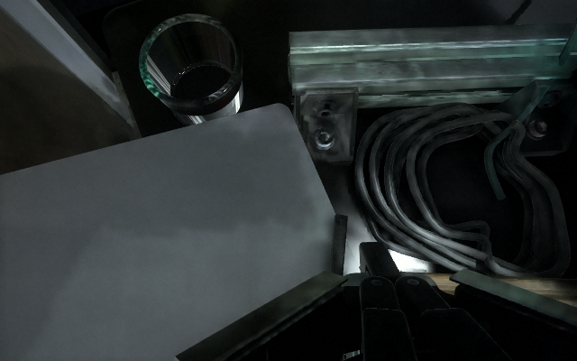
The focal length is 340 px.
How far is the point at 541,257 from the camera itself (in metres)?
0.217

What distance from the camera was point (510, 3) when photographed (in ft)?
0.955

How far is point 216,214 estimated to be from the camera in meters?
0.195

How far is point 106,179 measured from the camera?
188 millimetres

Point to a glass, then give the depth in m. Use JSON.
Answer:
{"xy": [194, 92], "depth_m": 0.256}

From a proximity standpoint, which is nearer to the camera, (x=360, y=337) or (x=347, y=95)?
(x=360, y=337)

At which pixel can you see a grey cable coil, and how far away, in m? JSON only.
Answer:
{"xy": [438, 250], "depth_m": 0.225}

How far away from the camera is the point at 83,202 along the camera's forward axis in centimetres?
18.2

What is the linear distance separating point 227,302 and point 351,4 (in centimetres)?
25.0

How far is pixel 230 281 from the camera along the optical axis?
0.187m

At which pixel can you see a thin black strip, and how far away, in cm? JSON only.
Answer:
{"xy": [340, 232], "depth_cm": 20.4}

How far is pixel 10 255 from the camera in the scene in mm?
167

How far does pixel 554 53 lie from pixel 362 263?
21.1 centimetres

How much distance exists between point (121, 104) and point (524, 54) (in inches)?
44.52

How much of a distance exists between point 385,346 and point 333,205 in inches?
6.62

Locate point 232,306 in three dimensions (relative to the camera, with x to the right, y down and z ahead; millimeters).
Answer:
(-30, 67, 183)

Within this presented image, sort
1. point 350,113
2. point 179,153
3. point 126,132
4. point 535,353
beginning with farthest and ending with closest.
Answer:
point 126,132 > point 350,113 > point 179,153 > point 535,353

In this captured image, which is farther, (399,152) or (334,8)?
(334,8)

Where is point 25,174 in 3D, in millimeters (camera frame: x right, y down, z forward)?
(-138, -3, 179)

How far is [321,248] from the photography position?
203 millimetres
